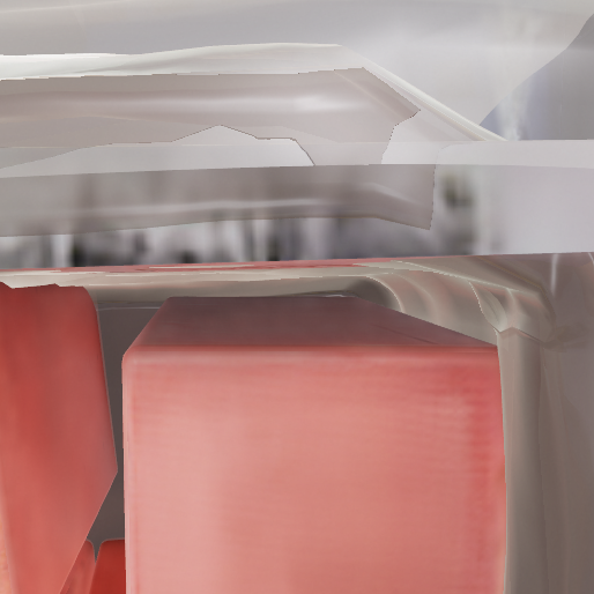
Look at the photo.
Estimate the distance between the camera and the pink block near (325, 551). approximately 0.178 metres
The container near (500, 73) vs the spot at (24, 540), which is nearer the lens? the container near (500, 73)
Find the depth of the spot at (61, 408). approximately 0.243 metres
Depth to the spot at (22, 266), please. approximately 0.121 metres
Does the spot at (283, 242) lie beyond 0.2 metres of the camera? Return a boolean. false
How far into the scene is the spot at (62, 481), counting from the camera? approximately 0.231 metres
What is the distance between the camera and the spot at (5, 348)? approximately 0.184 metres
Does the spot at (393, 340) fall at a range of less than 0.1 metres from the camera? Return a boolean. false
